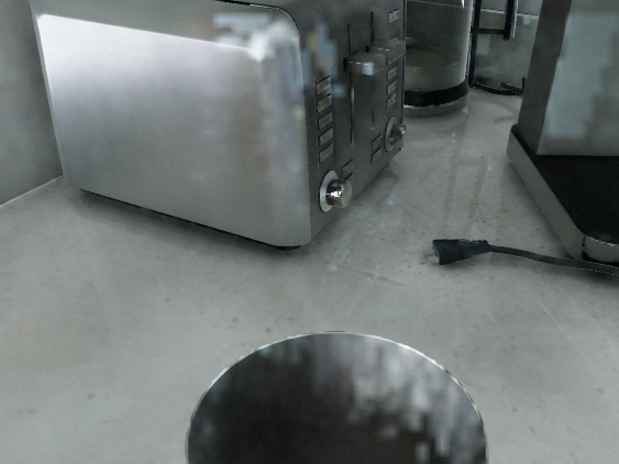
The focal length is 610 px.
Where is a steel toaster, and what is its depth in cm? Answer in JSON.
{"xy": [176, 63], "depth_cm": 46.3}
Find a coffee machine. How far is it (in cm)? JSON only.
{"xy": [607, 96], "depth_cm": 59.8}
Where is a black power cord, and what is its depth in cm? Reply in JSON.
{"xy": [451, 250], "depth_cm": 52.1}
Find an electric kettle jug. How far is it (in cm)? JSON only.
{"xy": [442, 19], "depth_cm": 75.9}
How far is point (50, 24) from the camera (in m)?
0.498
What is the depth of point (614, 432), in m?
0.377
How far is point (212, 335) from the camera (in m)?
0.441
